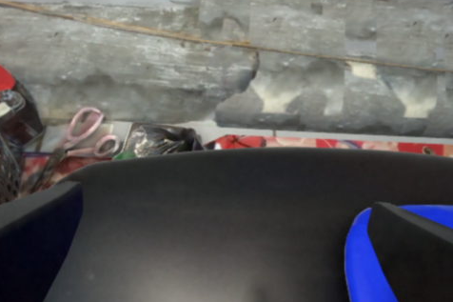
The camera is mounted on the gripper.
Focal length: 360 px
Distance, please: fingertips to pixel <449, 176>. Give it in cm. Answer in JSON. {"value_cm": 27.9}
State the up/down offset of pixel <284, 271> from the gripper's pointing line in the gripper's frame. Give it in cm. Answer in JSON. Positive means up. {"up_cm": -11.4}
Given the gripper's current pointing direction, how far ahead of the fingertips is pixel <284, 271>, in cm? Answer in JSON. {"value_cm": 11.7}
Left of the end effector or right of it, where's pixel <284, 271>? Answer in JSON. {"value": "right"}
